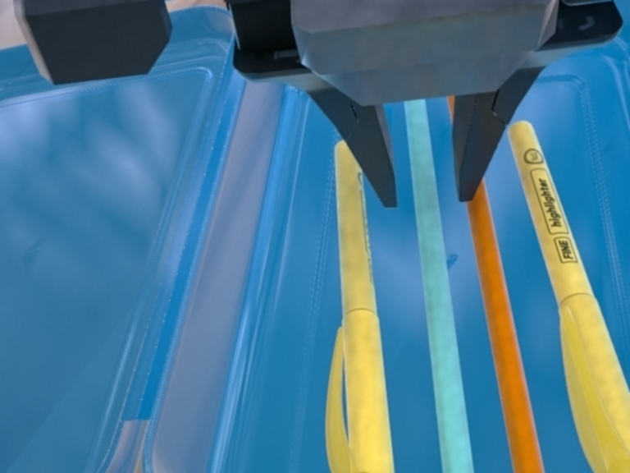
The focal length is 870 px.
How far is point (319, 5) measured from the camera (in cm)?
13.7

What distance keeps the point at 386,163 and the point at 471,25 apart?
10.9 cm

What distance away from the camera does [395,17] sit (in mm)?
133

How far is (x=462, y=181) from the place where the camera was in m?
0.25

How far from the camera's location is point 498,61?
0.14 meters

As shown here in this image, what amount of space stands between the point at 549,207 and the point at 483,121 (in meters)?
0.04

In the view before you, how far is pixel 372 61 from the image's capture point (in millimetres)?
141

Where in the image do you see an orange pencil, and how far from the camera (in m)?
[494,275], 0.244 m

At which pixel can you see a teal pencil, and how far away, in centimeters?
(458,462), 20.8 centimeters

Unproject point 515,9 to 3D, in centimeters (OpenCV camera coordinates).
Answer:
(3.0, -3.4, 13.1)

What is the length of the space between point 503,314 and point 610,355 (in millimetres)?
30

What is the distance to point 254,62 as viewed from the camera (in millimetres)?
201

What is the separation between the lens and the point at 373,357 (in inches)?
9.10

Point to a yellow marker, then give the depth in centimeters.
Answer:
[527,148], 27.6 centimeters

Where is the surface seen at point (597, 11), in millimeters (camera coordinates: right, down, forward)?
(65, -52, 200)

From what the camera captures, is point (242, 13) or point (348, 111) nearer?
point (242, 13)

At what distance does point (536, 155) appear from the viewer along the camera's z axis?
0.897 feet

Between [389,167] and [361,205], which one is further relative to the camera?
[361,205]

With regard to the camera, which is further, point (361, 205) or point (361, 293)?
point (361, 205)

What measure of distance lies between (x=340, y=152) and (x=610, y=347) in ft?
0.38
